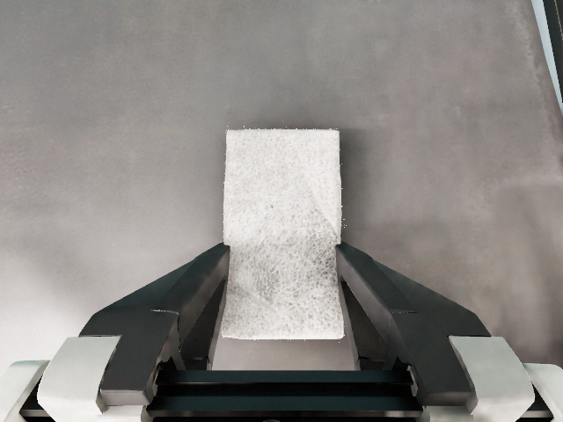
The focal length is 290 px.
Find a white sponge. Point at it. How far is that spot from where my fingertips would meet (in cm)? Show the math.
Where the fingertips would meet: at (282, 246), depth ~ 15.3 cm
White sponge: at (277, 293), depth ~ 13.7 cm
Ahead = object depth - fingertip depth = 13.7 - 15.3 = -1.6 cm
Right of the fingertips ~ -0.3 cm
Down from the fingertips ~ 2.0 cm
Total distance = sqrt(ahead**2 + right**2 + down**2) = sqrt((-1.6)**2 + (-0.3)**2 + 2.0**2) = 2.6 cm
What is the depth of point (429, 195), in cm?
17.1
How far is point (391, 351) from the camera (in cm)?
8.3
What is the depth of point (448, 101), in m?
0.180
